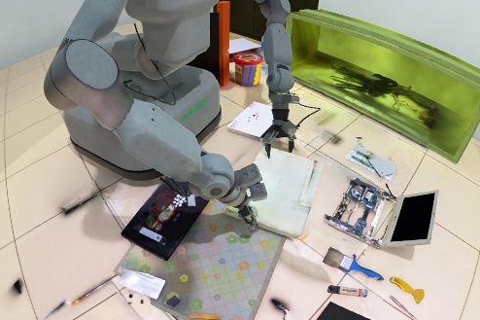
### What's the minimum gripper opening that fits around the striped tub seen at 248,62? Give it in centimetres.
14.5 centimeters

### Between the striped tub seen at 248,62 and the pastel flowered mat seen at 223,252, which is nearer the lens?
The pastel flowered mat

### What's the camera depth reading for the blue handled brush seen at 338,262? Give it in centimetres.
74.0 centimeters

